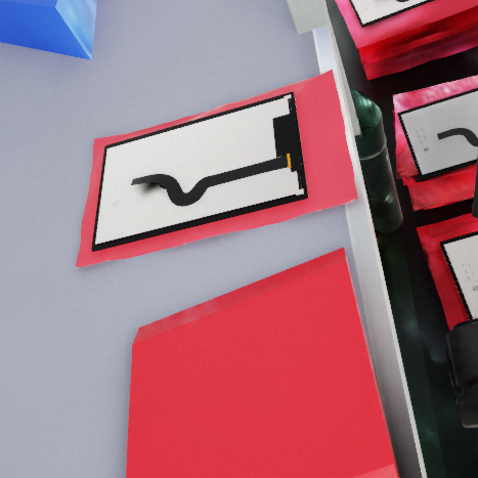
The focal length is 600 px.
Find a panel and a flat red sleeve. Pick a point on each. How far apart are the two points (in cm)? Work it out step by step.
Panel: pixel (165, 172), depth ~ 63.2 cm
Flat red sleeve: pixel (329, 175), depth ~ 57.0 cm
Difference in the image plane ~ 16.7 cm
Depth difference = 63.2 - 57.0 = 6.2 cm
Distance = sqrt(difference in the image plane**2 + depth difference**2) = sqrt(16.7**2 + 6.2**2) = 17.8 cm
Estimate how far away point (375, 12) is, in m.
1.251
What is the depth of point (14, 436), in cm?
52.1
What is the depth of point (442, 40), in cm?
123.6
